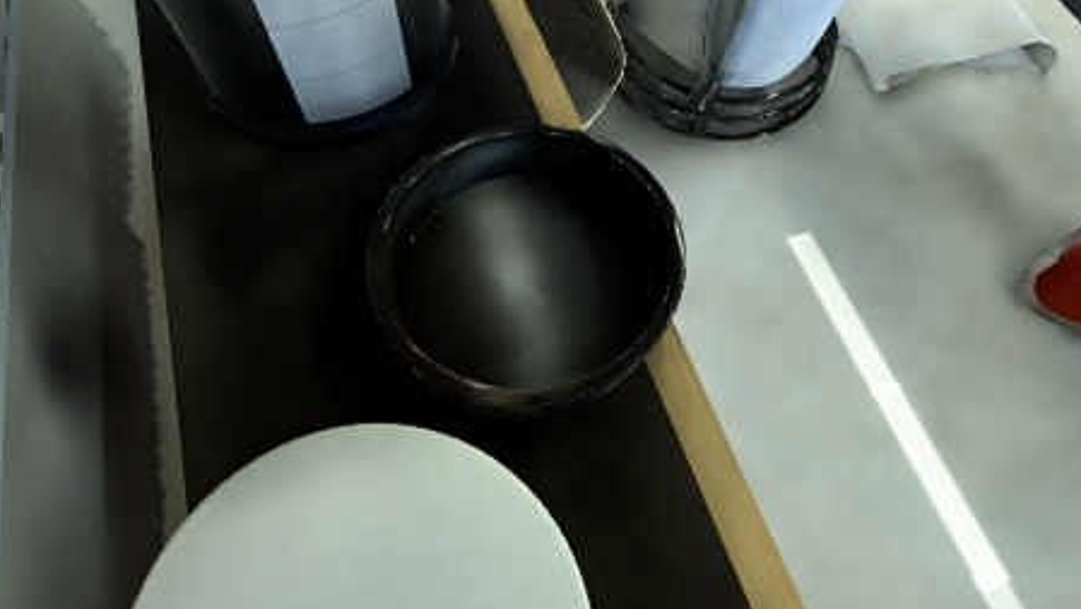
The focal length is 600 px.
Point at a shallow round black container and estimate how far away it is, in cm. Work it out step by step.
Position in the image: (535, 328)
Opposite edges: (420, 161), (630, 371)
Size in pixels = √((630 - 420)² + (371 - 161)²) = 297 px
True size ≈ 6.6 cm
Depth = focal length × true size / size in pixels = 600 × 6.6 / 297 = 13.3 cm
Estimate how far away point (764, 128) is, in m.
0.408
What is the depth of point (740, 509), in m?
0.127
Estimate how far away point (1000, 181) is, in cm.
39.8
